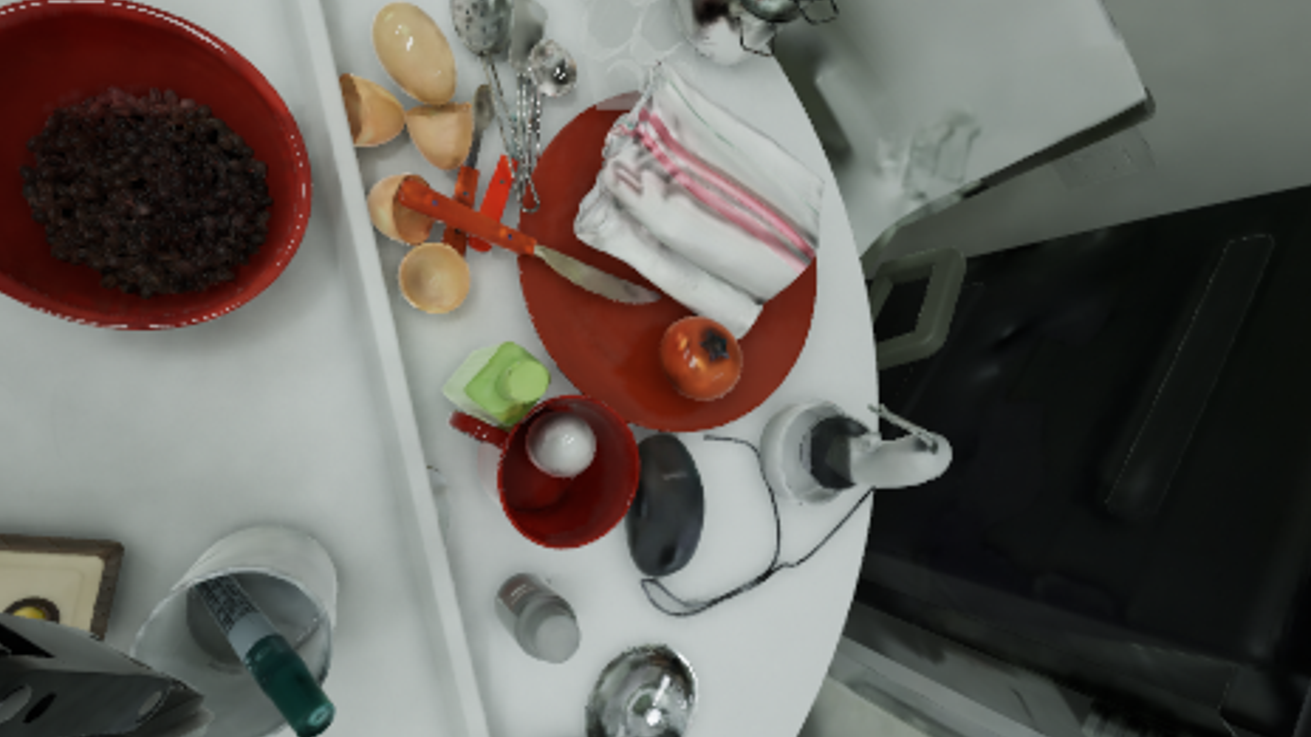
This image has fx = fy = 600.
1. I'd like the real length of the white striped towel located at (724, 210), please. (in mm)
169
2. What distance separates the white striped towel located at (724, 210) from the camera, in mm?
397
3. What depth does the camera see the tea towel located at (600, 224) at, in mm?
413
4. Tell me the distance from the viewpoint to the red-handled knife located at (453, 216). (in mm)
372
